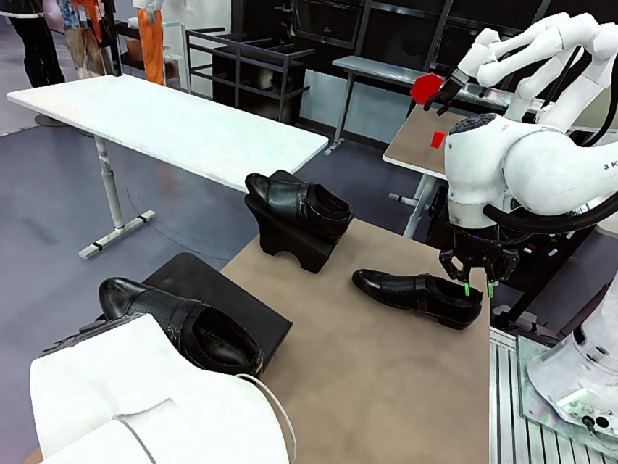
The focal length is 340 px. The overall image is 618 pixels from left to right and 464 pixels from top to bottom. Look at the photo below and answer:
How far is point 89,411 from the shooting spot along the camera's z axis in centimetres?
18.4

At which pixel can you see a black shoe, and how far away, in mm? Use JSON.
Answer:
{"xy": [312, 201], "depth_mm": 760}

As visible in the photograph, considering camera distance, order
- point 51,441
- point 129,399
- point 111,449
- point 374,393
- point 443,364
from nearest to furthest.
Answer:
point 111,449, point 129,399, point 51,441, point 374,393, point 443,364

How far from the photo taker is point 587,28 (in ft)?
4.319

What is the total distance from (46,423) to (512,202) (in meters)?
0.672

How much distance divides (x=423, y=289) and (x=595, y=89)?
1.338 m

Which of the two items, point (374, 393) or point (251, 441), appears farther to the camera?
point (374, 393)

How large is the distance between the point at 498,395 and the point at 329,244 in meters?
0.523

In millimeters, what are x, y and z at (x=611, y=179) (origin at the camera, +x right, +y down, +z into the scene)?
(375, -65, 431)

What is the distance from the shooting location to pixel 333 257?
880 millimetres

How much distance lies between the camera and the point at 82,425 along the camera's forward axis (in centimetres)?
18.5

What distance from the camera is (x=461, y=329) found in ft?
2.461

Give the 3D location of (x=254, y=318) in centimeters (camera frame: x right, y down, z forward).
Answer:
(-9.6, 15.3, 59.1)

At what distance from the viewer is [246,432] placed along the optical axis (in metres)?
0.160

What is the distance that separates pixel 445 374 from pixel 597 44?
4.666 feet

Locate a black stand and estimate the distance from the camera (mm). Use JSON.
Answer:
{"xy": [295, 236], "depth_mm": 786}

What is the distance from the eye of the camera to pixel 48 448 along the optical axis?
0.621ft

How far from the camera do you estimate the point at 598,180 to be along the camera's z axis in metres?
0.432

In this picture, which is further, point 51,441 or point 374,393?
point 374,393
